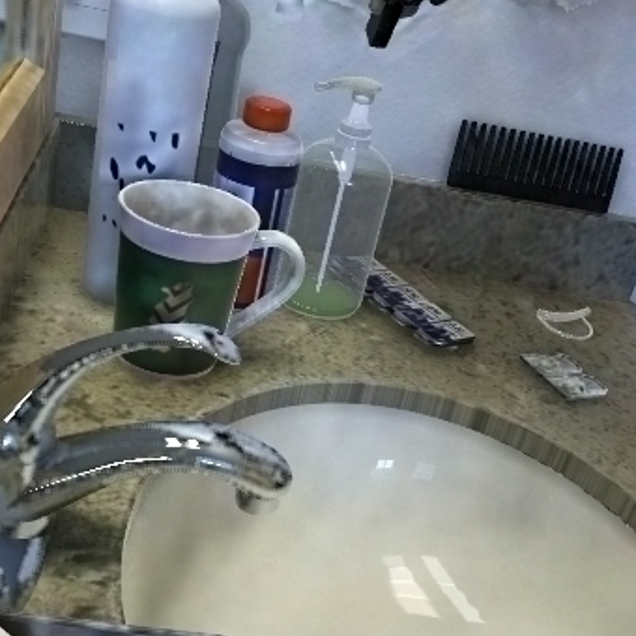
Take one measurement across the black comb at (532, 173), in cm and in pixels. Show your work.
True span: about 5.7 cm
Edges: (528, 199), (540, 134)
Span in the image = sqrt((540 - 528)^2 + (199 - 134)^2) = 66 px
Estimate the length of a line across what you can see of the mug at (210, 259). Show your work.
True span: about 12.3 cm
Edges: (118, 255), (304, 264)
Span in the image = sqrt((304 - 118)^2 + (264 - 255)^2) = 186 px
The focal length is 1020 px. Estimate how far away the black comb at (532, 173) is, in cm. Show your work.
Depth = focal length * true span / span in the image = 1020 * 5.7 / 66 = 88.1 cm
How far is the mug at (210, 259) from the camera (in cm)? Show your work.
Depth = focal length * true span / span in the image = 1020 * 12.3 / 186 = 67.5 cm
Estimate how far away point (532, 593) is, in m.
0.712
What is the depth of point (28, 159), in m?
0.723
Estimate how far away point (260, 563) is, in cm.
72.5
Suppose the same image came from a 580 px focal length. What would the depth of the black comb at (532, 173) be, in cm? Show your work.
Depth = focal length * true span / span in the image = 580 * 5.7 / 66 = 50.1 cm
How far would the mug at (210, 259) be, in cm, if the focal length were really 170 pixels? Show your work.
Depth = focal length * true span / span in the image = 170 * 12.3 / 186 = 11.2 cm
